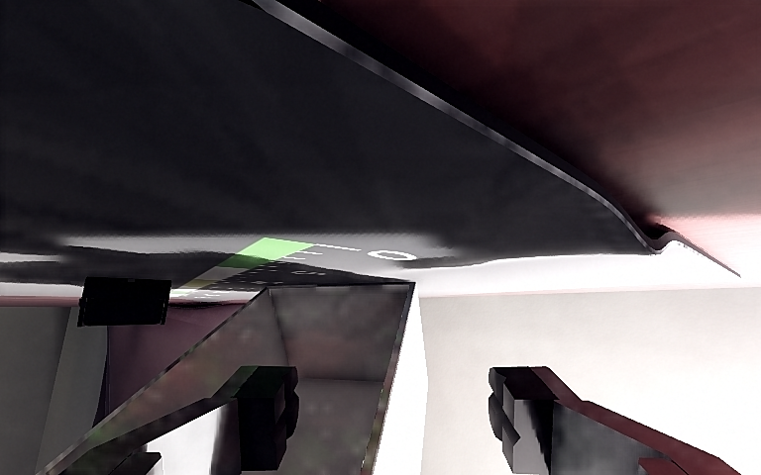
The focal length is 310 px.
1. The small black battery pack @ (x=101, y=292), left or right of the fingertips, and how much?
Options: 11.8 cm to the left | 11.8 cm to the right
11.8 cm to the left
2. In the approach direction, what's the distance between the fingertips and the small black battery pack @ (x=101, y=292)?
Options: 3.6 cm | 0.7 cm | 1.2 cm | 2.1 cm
3.6 cm
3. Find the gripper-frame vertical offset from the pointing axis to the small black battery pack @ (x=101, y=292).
1.7 cm up
